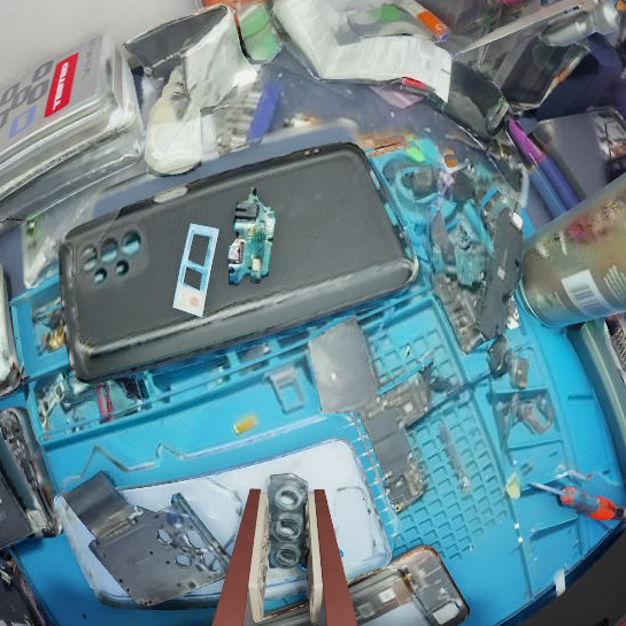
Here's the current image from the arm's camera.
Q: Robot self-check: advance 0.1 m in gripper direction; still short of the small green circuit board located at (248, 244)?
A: Nope.
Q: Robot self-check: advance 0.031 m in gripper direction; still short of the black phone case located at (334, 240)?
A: Yep.
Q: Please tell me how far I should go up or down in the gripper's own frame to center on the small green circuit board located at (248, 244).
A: 0.092 m up.
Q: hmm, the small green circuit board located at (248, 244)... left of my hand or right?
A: left
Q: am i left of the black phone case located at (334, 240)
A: Yep.
